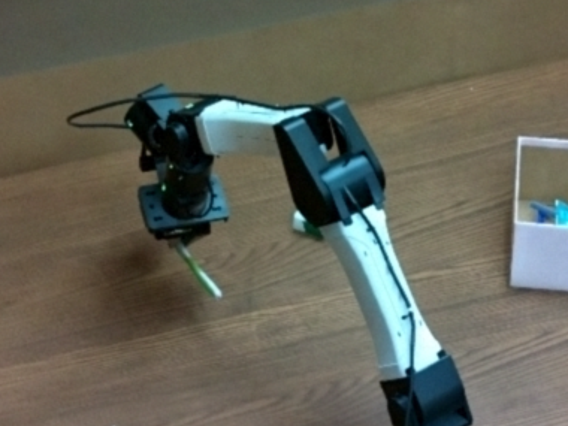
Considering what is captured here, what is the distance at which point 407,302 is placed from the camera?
4.10 meters

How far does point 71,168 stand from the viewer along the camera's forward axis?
4.70 m

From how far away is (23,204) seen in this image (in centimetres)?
463.6

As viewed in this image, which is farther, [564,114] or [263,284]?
[564,114]

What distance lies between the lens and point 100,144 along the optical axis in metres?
4.71

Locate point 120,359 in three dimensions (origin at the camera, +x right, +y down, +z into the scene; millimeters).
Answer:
(-201, 180, 4396)

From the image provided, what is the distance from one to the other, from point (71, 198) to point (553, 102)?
691 millimetres

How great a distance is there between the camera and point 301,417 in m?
4.32

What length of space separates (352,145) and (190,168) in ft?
0.94

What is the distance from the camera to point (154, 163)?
4.44m

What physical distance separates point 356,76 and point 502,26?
21.8 cm

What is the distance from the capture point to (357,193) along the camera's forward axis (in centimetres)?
409.5

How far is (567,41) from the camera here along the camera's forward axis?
194.04 inches

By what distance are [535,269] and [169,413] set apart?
52.5 cm

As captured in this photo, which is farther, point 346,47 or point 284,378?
point 346,47

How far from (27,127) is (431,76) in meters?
0.58

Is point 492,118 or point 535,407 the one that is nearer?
point 535,407

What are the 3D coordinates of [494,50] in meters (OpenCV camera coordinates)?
(0.287, -0.223, 4.888)

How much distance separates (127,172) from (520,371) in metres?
0.63

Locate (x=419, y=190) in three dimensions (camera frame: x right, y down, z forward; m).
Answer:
(0.178, -0.029, 4.693)

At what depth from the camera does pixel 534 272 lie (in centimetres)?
452.1
